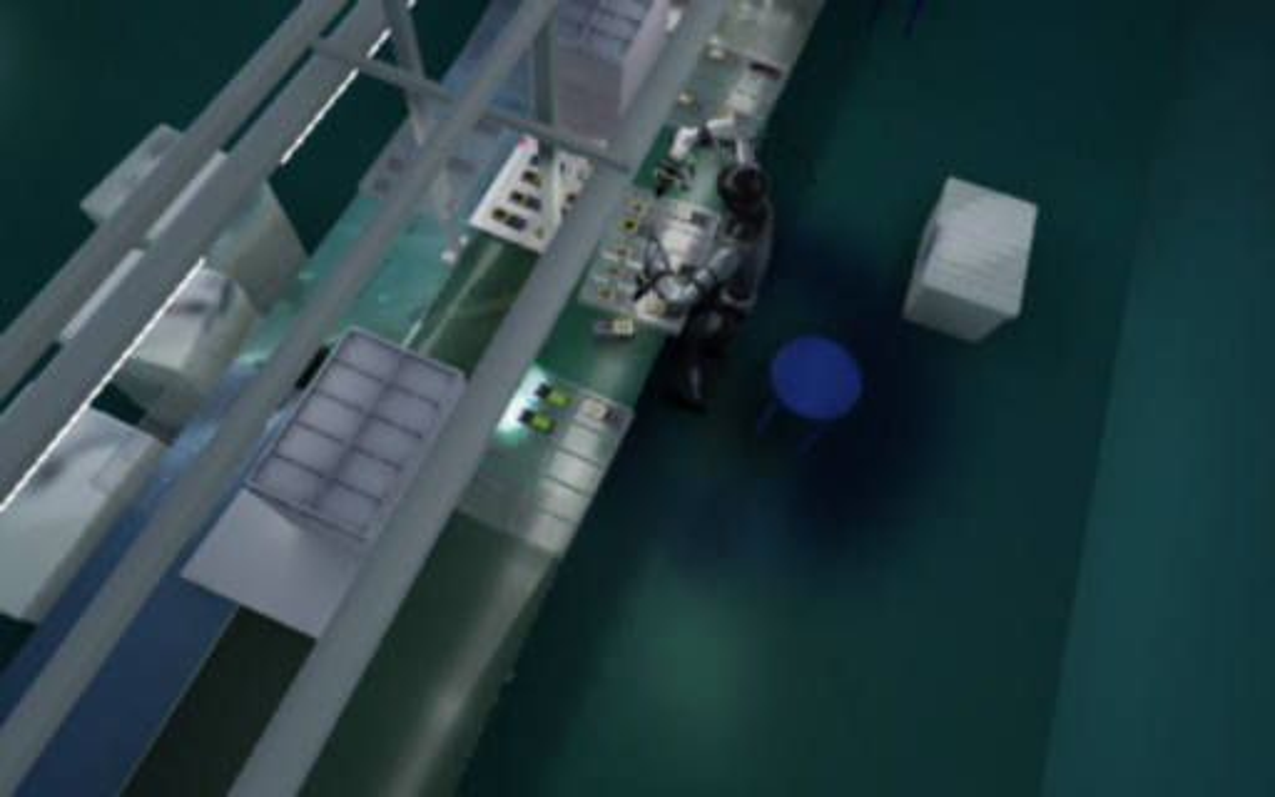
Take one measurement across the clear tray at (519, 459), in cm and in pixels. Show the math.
True size ≈ 48.9 cm
Opposite edges: (508, 534), (580, 388)
Size in pixels = √((580 - 508)² + (534 - 388)²) = 163 px
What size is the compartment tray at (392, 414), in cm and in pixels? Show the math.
True size ≈ 48.7 cm
Opposite edges: (304, 515), (403, 346)
Size in pixels = √((403 - 304)² + (515 - 346)²) = 196 px
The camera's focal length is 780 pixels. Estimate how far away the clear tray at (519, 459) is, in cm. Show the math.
Distance from the camera = focal length × true size / size in pixels = 780 × 48.9 / 163 = 234.0 cm
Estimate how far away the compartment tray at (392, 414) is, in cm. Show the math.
Distance from the camera = focal length × true size / size in pixels = 780 × 48.7 / 196 = 193.8 cm
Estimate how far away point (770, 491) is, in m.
3.07
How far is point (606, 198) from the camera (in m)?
1.76
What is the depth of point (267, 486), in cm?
185.9
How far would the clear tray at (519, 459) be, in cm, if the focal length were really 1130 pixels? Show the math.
Distance from the camera = focal length × true size / size in pixels = 1130 × 48.9 / 163 = 339.0 cm
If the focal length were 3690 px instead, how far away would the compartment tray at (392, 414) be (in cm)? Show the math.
Distance from the camera = focal length × true size / size in pixels = 3690 × 48.7 / 196 = 916.9 cm
